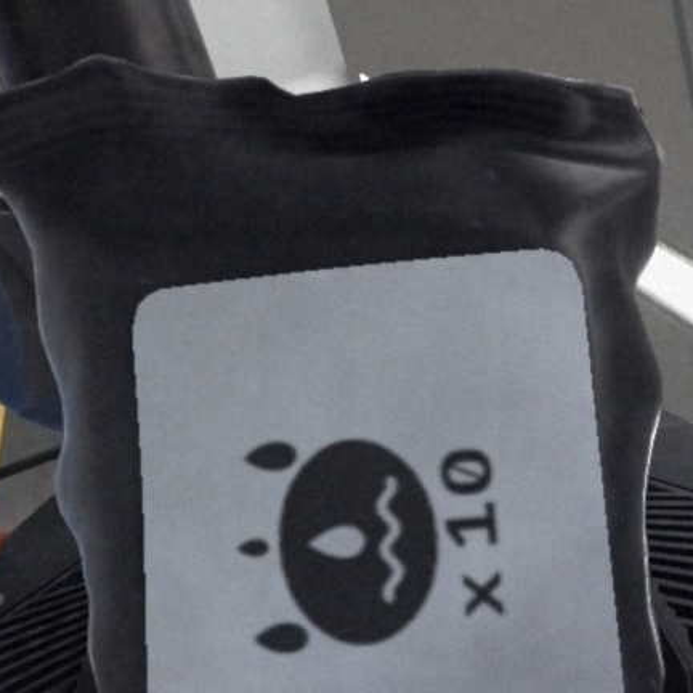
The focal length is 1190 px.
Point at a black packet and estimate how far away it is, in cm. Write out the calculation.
Position in the image: (303, 502)
Endpoints: (54, 373), (660, 373)
Size in pixels = 660 - 54 = 606 px
Actual size ≈ 7.6 cm
Depth = focal length · actual size / size in pixels = 1190 · 7.6 / 606 = 14.9 cm
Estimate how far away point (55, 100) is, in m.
0.156
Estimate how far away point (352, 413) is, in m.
0.138
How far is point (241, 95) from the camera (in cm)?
15.9
